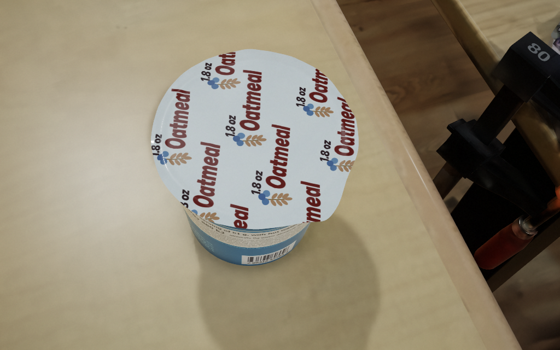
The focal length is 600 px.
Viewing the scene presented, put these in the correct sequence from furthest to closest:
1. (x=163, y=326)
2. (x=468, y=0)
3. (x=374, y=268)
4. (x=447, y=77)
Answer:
(x=447, y=77)
(x=468, y=0)
(x=374, y=268)
(x=163, y=326)

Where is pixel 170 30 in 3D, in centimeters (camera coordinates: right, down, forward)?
(-7.6, -10.0, 41.4)

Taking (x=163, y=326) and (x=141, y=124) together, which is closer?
(x=163, y=326)

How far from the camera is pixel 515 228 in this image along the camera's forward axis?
447 millimetres

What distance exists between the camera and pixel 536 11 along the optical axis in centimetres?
43.1

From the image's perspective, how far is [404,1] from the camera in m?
1.52

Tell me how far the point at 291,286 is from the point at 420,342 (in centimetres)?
7.6

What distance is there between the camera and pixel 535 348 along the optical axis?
1.11 metres

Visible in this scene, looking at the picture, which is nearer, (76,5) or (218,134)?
(218,134)

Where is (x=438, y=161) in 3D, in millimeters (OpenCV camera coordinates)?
(344, -29, 1297)

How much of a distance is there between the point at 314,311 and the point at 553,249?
3.419 ft

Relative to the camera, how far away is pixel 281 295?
1.081ft

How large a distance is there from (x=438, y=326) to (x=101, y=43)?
0.28 meters

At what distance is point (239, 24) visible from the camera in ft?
1.38

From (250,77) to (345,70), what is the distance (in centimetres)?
13.1

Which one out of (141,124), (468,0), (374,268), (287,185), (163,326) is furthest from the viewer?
(468,0)

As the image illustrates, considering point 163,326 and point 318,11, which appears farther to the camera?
point 318,11

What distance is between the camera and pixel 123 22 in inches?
16.31

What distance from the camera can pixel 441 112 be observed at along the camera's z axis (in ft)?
4.47

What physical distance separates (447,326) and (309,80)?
154 millimetres

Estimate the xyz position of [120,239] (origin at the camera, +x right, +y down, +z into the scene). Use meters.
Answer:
(-0.090, 0.036, 0.338)

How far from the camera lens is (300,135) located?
0.28m

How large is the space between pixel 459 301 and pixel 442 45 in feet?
4.02
